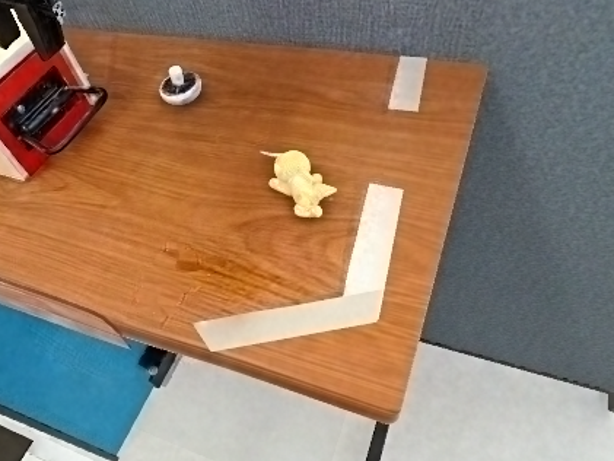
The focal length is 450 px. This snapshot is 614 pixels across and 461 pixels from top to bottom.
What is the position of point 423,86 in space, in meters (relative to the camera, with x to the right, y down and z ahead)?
(0.123, -0.149, 0.499)

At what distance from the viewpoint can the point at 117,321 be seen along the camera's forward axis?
1.170 ft

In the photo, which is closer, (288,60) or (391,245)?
(391,245)

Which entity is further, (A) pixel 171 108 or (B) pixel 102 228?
(A) pixel 171 108

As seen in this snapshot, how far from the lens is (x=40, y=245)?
416 mm

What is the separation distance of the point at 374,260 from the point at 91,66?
47.7 cm

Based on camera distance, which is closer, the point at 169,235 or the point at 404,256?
the point at 404,256

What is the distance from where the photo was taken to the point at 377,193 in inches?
16.25

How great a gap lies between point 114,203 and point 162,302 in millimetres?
136

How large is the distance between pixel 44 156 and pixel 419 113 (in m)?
0.403

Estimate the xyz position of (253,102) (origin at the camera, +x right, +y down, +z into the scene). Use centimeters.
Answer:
(-6.1, -14.0, 51.5)

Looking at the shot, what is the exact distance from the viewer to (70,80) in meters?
0.505

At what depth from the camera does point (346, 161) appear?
1.451 feet

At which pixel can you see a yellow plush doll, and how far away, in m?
(288,178), 0.412 m

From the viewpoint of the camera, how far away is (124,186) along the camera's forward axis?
0.454 m

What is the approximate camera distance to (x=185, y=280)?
374 mm

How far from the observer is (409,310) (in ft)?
1.106

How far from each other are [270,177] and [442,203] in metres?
0.161
